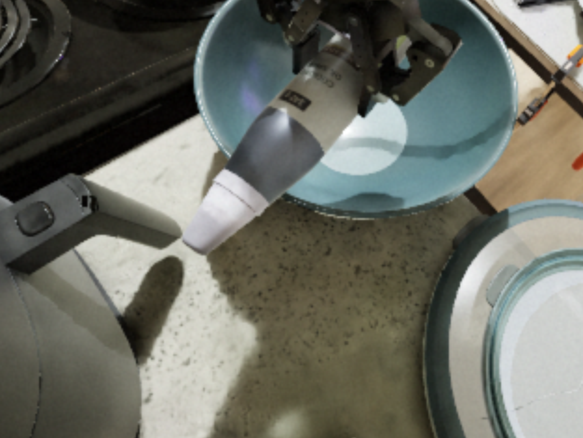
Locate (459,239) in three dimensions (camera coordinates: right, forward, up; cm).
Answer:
(17.9, 46.0, -2.0)

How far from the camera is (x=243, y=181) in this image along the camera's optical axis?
0.296 meters

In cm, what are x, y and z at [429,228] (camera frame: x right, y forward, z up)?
(14.9, 46.7, -0.8)

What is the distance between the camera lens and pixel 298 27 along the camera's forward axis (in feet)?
0.874

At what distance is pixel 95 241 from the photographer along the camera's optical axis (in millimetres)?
490

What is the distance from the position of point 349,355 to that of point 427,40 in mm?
304

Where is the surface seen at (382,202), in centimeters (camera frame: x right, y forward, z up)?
(9.4, 44.1, 1.9)

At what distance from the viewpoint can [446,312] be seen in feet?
1.396

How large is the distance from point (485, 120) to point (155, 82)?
0.335 m

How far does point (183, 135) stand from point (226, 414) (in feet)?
0.859

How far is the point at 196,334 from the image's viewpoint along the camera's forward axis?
0.458 m

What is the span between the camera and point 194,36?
50.2cm

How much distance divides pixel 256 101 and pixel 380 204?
0.170 m

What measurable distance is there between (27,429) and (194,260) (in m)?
0.202

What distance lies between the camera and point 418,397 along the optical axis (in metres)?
0.425

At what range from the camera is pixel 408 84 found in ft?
0.815

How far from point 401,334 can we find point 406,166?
0.164m

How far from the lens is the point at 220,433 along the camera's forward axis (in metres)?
0.434
